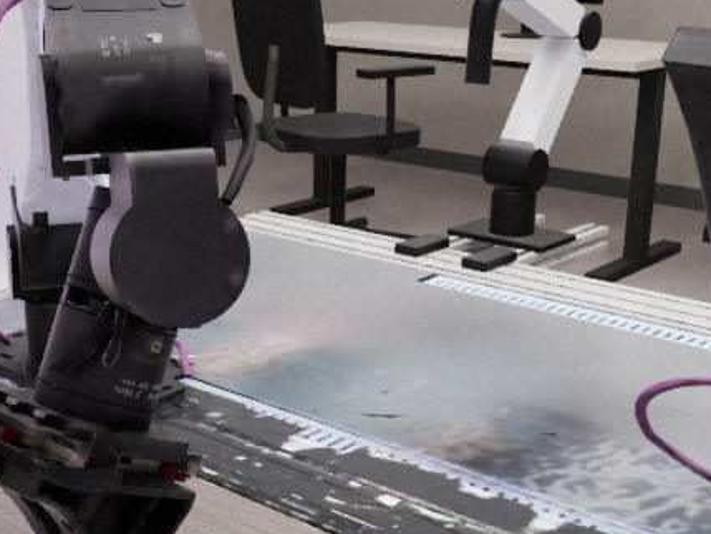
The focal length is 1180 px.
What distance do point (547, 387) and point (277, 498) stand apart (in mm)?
293

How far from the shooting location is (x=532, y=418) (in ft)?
2.930

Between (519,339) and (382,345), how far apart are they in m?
0.126

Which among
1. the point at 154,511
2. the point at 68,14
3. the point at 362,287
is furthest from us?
the point at 362,287

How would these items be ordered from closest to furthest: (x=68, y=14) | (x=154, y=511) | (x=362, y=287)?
(x=68, y=14)
(x=154, y=511)
(x=362, y=287)

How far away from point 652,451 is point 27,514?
463 mm

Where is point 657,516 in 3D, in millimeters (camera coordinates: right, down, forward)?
(189, 157, 746)

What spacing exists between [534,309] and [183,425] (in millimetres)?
426

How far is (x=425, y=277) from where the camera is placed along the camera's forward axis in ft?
4.213

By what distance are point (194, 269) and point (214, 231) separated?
1.7 cm

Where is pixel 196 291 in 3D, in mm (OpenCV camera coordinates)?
(-63, 10, 469)

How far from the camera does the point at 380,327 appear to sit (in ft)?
3.587

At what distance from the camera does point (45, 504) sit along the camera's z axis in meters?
0.503

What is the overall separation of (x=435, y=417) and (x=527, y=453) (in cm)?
8.7

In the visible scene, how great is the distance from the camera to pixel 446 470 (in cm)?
81.0

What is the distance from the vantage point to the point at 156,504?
0.578m

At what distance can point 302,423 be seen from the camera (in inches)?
34.71

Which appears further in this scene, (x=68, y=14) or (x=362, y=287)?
(x=362, y=287)

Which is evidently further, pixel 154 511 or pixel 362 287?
pixel 362 287

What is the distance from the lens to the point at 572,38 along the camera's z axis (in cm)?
140.9

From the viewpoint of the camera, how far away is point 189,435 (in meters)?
0.844

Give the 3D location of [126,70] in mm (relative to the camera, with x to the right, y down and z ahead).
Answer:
(-101, -86, 522)

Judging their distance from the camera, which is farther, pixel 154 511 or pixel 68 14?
pixel 154 511
